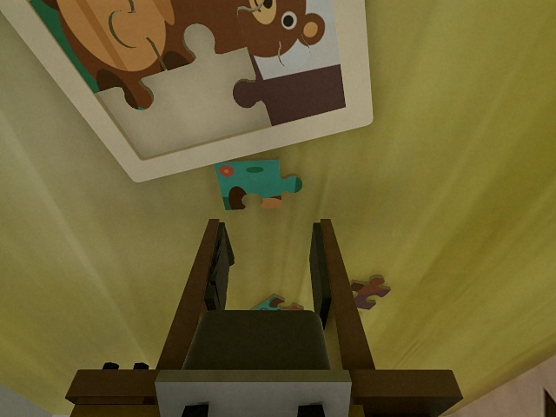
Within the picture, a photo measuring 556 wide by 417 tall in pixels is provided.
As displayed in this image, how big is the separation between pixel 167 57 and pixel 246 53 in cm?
2.7

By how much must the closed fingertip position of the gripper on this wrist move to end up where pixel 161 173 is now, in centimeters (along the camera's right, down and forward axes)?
(-4.9, -3.1, 0.1)

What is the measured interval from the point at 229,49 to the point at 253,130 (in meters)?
0.030

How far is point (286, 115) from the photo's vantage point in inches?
4.47

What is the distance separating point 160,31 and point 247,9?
0.094 ft

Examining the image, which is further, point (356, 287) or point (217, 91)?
point (356, 287)

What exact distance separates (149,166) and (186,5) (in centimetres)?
6.6

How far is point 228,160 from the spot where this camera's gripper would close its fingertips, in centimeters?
4.1

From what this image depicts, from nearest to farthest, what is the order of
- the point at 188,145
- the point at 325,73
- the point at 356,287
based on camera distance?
the point at 325,73
the point at 188,145
the point at 356,287

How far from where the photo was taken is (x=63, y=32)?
0.311 ft

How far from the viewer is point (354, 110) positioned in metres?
0.112

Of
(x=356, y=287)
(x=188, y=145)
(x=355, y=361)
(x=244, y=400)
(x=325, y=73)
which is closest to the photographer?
(x=244, y=400)

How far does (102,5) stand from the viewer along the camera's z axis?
90 mm

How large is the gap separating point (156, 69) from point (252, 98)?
3.4 cm

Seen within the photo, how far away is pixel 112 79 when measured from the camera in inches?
4.12

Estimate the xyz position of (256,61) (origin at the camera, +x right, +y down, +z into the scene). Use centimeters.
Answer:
(-0.7, -5.0, 10.0)

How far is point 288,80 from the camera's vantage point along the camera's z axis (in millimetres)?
104

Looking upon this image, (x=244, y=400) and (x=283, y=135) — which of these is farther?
(x=283, y=135)

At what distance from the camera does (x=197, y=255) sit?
0.109m

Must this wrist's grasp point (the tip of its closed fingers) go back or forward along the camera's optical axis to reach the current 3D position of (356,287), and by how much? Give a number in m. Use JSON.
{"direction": "forward", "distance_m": 0.068}

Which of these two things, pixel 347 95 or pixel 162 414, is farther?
pixel 347 95

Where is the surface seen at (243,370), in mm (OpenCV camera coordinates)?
(-5, 23, 42)

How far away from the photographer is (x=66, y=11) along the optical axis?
9.1cm

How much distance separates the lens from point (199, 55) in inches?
4.00

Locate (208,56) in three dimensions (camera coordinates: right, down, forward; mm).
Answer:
(-24, -53, 102)

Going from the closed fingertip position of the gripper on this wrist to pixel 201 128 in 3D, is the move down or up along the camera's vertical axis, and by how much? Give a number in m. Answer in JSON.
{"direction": "up", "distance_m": 0.047}

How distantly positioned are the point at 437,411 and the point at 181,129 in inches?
5.00
